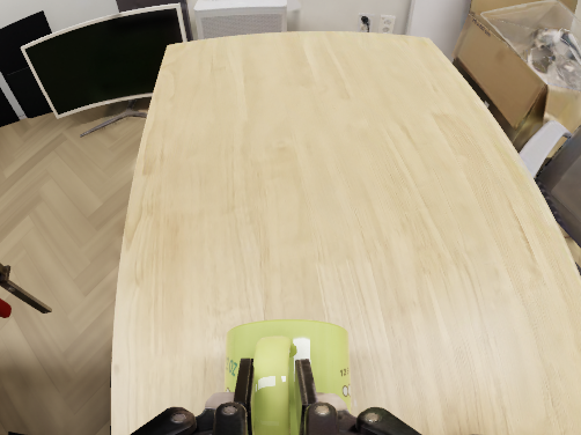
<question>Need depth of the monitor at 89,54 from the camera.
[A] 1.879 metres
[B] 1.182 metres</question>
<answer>[B] 1.182 metres</answer>
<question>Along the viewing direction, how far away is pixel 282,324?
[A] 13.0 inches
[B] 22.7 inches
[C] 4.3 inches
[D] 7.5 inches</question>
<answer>[D] 7.5 inches</answer>
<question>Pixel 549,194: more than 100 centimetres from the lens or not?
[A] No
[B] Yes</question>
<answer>[A] No</answer>
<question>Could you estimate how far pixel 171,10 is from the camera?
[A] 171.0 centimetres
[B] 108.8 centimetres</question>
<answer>[B] 108.8 centimetres</answer>
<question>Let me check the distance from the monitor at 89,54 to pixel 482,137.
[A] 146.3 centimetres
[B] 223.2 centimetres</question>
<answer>[A] 146.3 centimetres</answer>
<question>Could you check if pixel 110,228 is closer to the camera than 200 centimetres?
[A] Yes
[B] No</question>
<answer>[A] Yes</answer>
